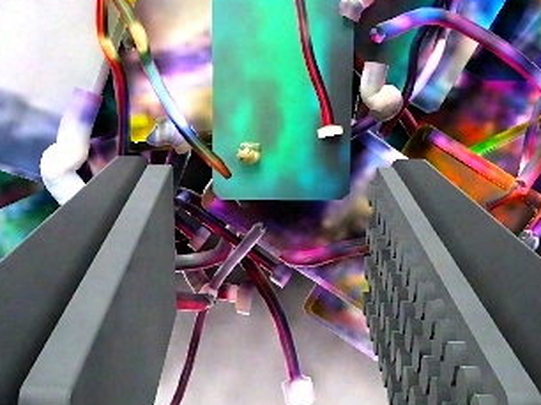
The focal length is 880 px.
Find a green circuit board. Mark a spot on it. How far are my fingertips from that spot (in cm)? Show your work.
Where the fingertips would meet: pixel (269, 245), depth ≈ 11.1 cm
Green circuit board: pixel (246, 52), depth ≈ 10.7 cm
Forward = object depth − fingertip depth = 10.7 − 11.1 = -0.4 cm
Right of the fingertips ≈ -0.3 cm
Down from the fingertips ≈ -2.3 cm
Total distance = √(forward² + right² + down²) = √((-0.4)² + (-0.3)² + (-2.3)²) = 2.4 cm
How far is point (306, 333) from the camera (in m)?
0.139
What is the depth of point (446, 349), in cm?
6.2
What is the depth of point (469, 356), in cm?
6.0
